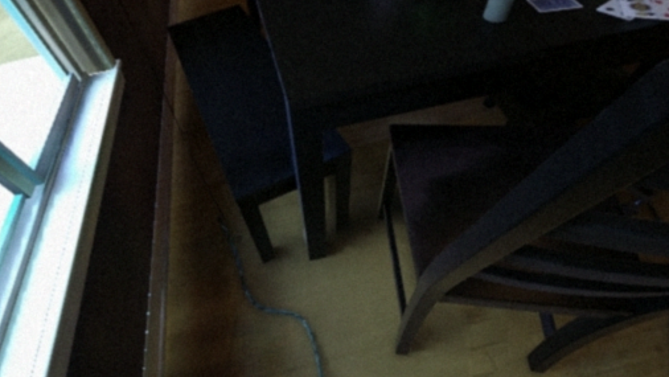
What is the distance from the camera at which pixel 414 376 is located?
1.037 meters

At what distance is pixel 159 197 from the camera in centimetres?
127.0

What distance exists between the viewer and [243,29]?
133.5cm

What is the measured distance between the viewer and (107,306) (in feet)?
2.615

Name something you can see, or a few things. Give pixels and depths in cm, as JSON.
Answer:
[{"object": "bench", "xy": [225, 73], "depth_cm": 116.4}, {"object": "black chair", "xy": [529, 246], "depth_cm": 47.8}]

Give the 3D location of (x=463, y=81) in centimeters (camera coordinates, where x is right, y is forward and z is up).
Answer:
(25.2, 71.8, 22.2)

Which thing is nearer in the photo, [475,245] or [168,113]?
[475,245]

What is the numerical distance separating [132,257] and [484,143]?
106.9 cm

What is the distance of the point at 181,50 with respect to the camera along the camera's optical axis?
1.258 metres

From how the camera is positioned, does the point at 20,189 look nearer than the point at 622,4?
Yes

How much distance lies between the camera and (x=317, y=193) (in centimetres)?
89.3

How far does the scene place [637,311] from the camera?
70.9cm

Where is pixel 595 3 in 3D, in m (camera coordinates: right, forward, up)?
(0.544, 0.788, 0.401)

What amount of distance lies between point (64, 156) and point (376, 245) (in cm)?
103.7

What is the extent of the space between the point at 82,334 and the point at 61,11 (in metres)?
0.916

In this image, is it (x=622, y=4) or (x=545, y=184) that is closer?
(x=545, y=184)

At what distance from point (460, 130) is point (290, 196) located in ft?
2.310

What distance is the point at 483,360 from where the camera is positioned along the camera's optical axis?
1.070 meters
